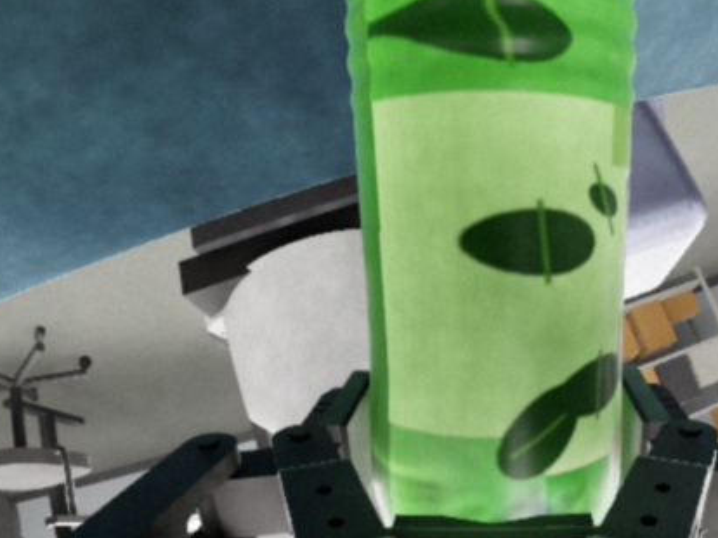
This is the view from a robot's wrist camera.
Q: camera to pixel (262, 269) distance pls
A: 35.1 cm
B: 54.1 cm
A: A
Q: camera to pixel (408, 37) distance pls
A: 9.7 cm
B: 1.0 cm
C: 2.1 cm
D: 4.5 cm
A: A
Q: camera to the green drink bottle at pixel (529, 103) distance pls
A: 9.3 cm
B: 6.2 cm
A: A
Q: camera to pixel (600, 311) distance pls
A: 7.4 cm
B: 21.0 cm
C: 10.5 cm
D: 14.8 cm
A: C
